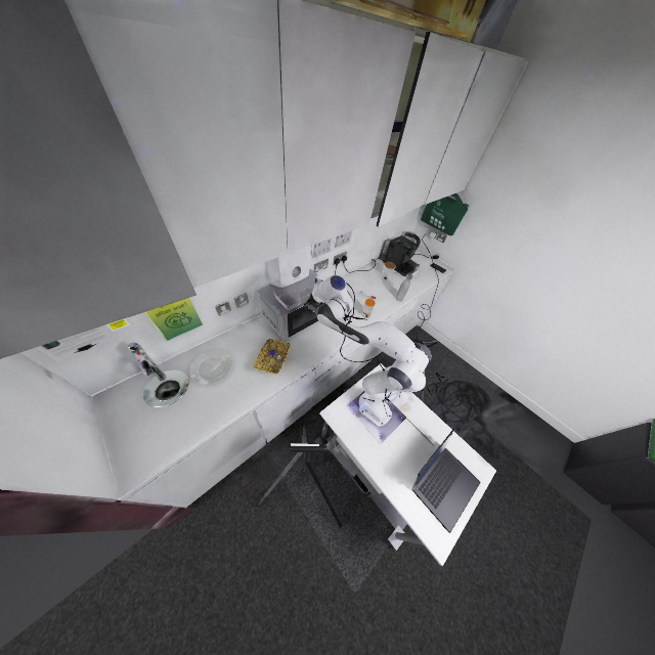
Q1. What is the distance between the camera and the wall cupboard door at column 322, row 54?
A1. 0.71 m

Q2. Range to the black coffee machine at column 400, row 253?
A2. 2.09 m

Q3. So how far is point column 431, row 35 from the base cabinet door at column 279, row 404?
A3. 1.83 m

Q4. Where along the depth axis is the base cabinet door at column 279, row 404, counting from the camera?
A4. 1.50 m

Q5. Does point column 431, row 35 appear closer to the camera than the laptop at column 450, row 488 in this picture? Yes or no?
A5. Yes

